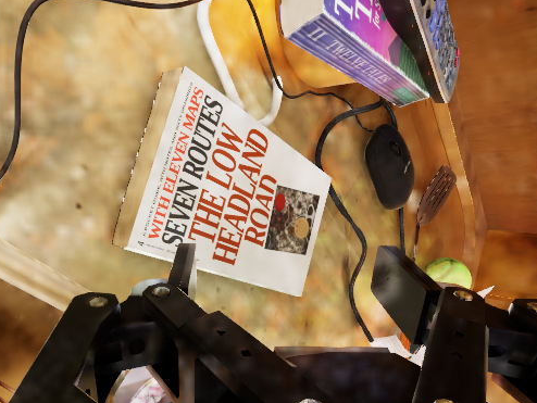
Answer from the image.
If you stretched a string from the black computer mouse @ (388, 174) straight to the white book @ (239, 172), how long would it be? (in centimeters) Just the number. 23.6
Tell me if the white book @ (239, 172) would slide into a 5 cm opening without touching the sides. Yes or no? No
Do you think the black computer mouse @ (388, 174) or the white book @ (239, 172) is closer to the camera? white book
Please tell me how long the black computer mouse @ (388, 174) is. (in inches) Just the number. 3.8
